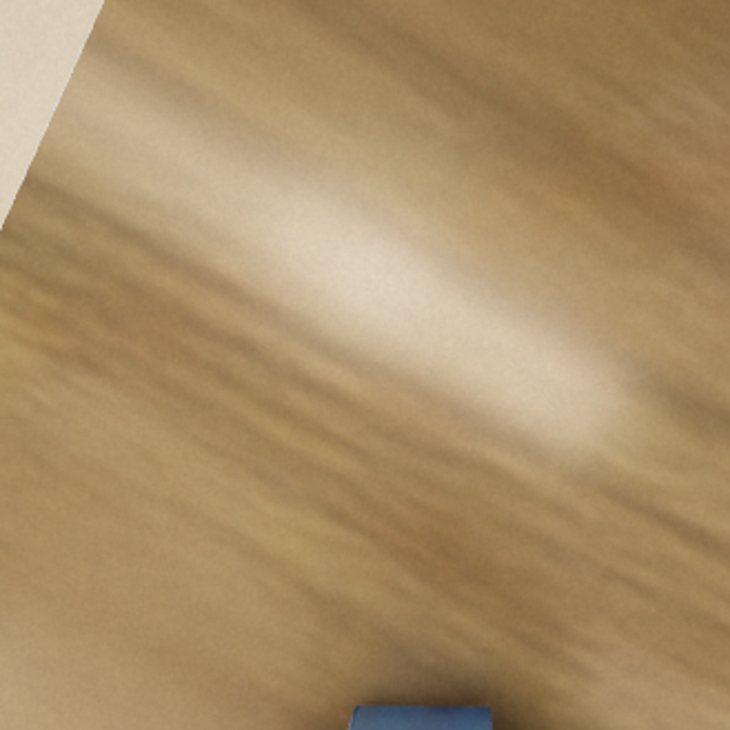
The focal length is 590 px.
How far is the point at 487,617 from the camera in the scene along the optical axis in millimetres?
111

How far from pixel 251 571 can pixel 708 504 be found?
0.295 feet

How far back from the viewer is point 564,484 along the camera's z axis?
4.18 inches

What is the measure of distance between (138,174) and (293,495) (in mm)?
63

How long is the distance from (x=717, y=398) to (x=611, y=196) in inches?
1.65

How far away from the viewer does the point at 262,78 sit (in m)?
0.109

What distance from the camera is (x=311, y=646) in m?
0.117

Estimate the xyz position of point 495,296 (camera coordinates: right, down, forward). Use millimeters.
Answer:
(25, -12, 105)

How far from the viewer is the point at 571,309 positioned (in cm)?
10.3

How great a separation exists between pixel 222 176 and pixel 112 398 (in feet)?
0.150

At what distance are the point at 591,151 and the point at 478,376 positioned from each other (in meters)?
0.044

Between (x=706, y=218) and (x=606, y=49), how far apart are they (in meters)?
0.033

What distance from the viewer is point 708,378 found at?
0.100 metres

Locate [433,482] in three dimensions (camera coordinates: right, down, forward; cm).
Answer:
(1.4, 2.3, 11.0)

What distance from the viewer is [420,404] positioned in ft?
0.358

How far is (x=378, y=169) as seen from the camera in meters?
0.107

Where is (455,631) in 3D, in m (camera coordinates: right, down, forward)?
(0.019, 0.054, 0.112)

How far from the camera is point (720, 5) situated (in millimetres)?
96
